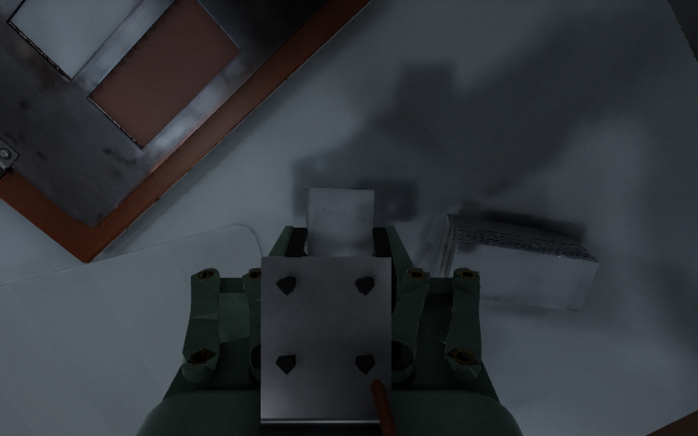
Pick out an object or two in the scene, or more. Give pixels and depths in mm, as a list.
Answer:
- white rectangular block (513, 266): 214 mm
- rectangular board (91, 182): 213 mm

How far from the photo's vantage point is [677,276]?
262 mm

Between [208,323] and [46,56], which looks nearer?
[208,323]

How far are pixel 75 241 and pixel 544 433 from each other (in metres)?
0.375

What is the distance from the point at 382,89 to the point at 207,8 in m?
0.096

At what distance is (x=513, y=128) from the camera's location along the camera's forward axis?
22.2 centimetres

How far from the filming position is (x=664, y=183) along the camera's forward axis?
237 mm

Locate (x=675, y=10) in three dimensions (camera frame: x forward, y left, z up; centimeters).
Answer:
(86.4, -74.1, 47.1)

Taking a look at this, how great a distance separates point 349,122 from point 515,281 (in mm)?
132

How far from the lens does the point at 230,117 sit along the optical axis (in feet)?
0.665

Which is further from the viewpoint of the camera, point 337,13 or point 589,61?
point 589,61

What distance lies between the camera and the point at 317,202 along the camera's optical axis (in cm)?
19.3

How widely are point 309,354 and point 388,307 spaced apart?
0.019 m

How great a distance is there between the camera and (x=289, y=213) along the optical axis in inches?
9.41

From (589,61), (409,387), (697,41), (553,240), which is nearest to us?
(409,387)

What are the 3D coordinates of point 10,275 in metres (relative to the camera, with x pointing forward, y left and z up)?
(0.252, 0.224, -0.038)

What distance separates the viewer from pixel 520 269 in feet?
0.706

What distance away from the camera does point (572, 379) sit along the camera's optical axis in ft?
0.967
